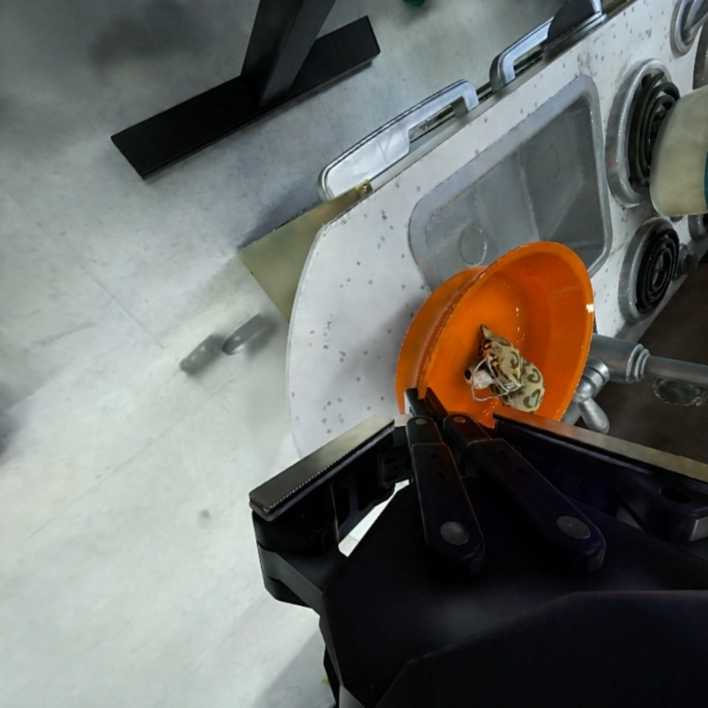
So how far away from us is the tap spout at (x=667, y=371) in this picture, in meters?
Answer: 0.256m
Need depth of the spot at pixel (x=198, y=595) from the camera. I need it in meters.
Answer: 0.804m
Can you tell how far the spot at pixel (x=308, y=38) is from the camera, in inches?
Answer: 18.1in
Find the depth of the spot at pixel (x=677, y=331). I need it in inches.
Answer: 16.9in
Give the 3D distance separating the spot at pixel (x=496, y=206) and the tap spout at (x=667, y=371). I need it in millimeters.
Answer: 226mm
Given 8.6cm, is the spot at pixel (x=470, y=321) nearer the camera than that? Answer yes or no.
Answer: no
